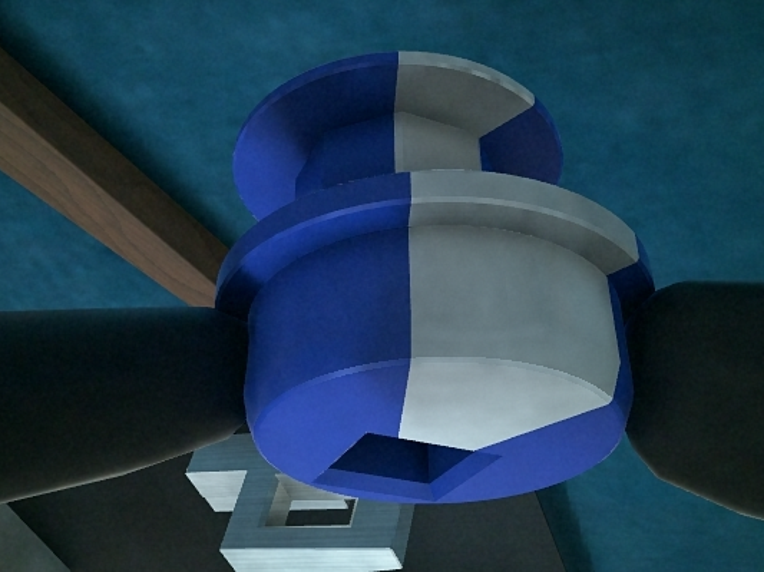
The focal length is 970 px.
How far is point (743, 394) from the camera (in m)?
0.072
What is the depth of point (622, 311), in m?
0.084
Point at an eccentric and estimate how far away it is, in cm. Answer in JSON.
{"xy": [383, 386], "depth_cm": 7.2}
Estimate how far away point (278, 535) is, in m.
0.181
